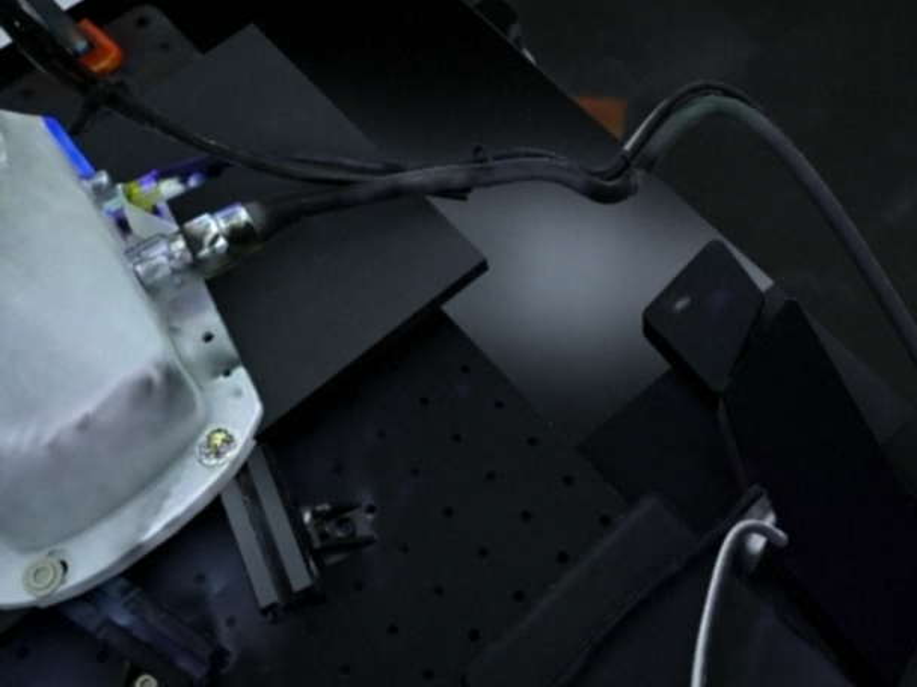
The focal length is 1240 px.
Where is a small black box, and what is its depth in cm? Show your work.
Location: (729, 315)
Edges: (671, 367), (755, 283)
Size in pixels = √((755 − 671)² + (367 − 283)²) = 119 px
True size ≈ 5.8 cm
Distance = focal length × true size ÷ size in pixels = 1240 × 5.8 ÷ 119 = 60.4 cm
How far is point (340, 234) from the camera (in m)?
0.602
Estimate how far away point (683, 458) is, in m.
0.586
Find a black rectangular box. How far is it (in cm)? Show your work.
Location: (831, 528)
Edges: (741, 363), (909, 661)
Size in pixels = √((909 − 741)² + (661 − 363)²) = 342 px
True size ≈ 14.7 cm
Distance = focal length × true size ÷ size in pixels = 1240 × 14.7 ÷ 342 = 53.3 cm
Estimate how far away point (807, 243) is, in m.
1.486
